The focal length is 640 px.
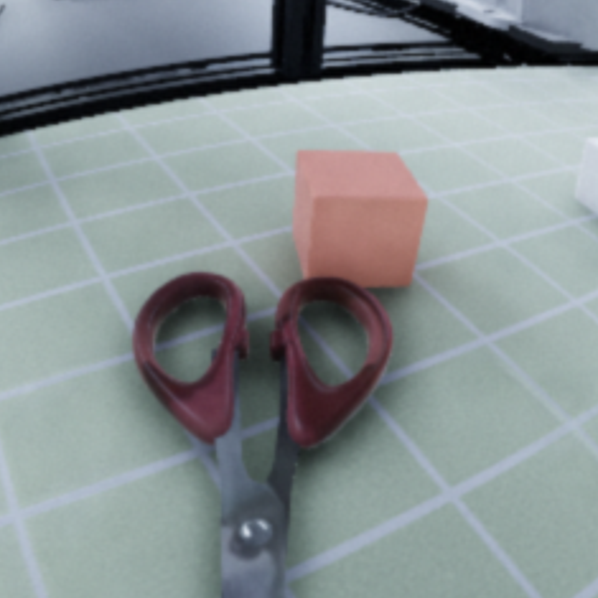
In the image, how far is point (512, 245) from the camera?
237 millimetres

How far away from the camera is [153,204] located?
0.790ft

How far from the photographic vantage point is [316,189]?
7.30 inches

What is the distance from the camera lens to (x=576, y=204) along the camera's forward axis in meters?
0.27

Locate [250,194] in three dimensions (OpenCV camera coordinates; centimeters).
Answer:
(-1.9, -4.1, 25.1)

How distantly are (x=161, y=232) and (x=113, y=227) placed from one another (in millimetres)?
19

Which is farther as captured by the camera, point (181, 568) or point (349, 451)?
point (349, 451)

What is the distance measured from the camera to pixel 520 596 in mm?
123

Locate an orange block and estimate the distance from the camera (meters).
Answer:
(380, 209), 0.187 meters

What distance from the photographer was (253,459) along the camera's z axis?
14.9 cm

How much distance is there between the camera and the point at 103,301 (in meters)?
0.19

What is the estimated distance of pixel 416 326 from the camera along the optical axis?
193mm

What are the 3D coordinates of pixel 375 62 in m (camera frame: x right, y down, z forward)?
(0.067, -0.203, 0.522)

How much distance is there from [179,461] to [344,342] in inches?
2.46

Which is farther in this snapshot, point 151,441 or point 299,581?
point 151,441

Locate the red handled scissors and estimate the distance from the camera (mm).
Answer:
(306, 400), 153 mm

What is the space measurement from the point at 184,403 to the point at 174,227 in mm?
95
